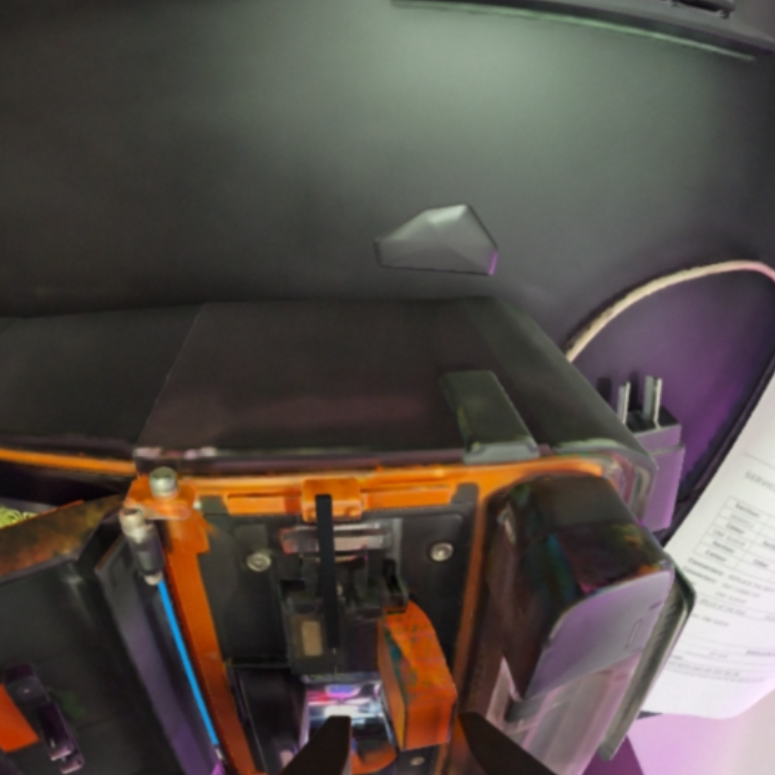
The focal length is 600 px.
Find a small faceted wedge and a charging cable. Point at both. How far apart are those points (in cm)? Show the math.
Small faceted wedge: pixel (455, 231), depth ~ 18.3 cm
Charging cable: pixel (665, 281), depth ~ 18.9 cm
Offset in the image plane ~ 7.7 cm
Depth offset = 18.9 - 18.3 = 0.6 cm
Total distance = sqrt(offset in the image plane**2 + depth offset**2) = sqrt(7.7**2 + 0.6**2) = 7.7 cm
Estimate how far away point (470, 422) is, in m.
0.118
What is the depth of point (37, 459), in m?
0.114
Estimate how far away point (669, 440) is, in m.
0.205
